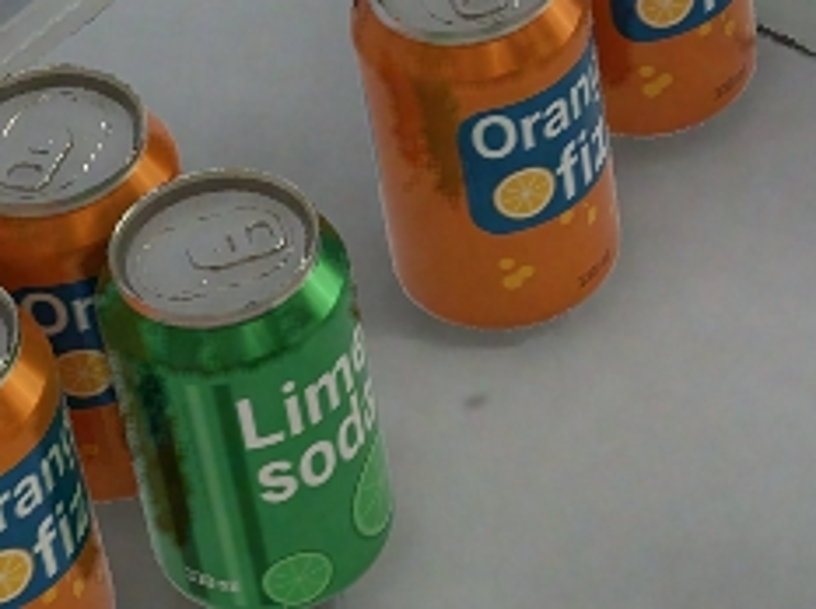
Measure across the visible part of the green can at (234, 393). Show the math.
Real size ~ 6.6 cm
Edges: (119, 416), (371, 366)
Size in the image = sqrt((371 - 119)**2 + (416 - 366)**2) = 257 px
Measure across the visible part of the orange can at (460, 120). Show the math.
Real size ~ 6.4 cm
Edges: (371, 137), (602, 95)
Size in the image = sqrt((602 - 371)**2 + (137 - 95)**2) = 235 px
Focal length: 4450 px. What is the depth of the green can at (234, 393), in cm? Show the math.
Depth = focal length * real size / size in the image = 4450 * 6.6 / 257 = 114.3 cm
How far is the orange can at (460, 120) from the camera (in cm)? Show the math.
Depth = focal length * real size / size in the image = 4450 * 6.4 / 235 = 121.2 cm
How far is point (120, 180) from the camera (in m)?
1.159
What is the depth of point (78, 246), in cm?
115.3
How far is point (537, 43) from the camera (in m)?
1.198
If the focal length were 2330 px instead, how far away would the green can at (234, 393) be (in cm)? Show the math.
Depth = focal length * real size / size in the image = 2330 * 6.6 / 257 = 59.8 cm
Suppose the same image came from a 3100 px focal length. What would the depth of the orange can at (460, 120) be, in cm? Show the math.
Depth = focal length * real size / size in the image = 3100 * 6.4 / 235 = 84.4 cm
